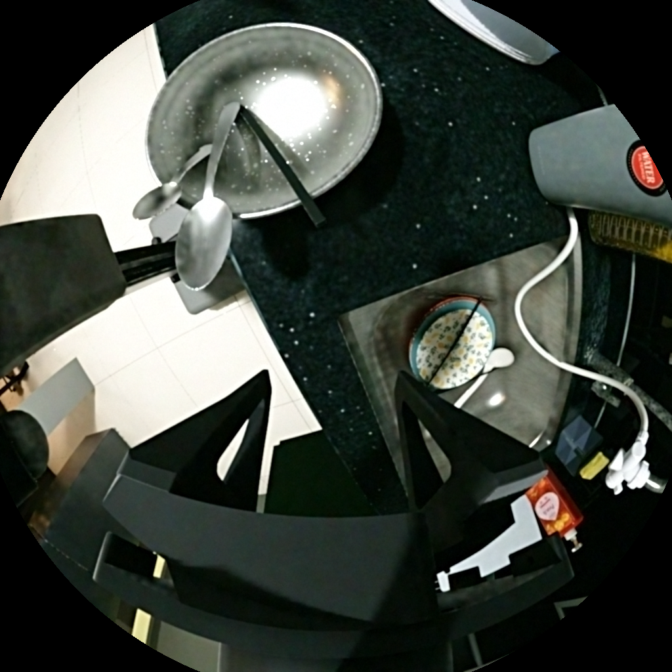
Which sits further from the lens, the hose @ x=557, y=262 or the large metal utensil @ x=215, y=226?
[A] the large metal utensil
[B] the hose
B
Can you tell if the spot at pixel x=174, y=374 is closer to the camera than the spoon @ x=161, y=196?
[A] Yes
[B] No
B
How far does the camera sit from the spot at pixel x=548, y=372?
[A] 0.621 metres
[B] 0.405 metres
B
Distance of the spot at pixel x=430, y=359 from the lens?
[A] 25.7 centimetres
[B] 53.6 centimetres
B
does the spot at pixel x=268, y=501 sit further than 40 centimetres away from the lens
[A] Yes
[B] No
A
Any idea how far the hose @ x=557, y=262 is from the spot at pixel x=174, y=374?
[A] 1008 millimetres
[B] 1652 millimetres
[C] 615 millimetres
B
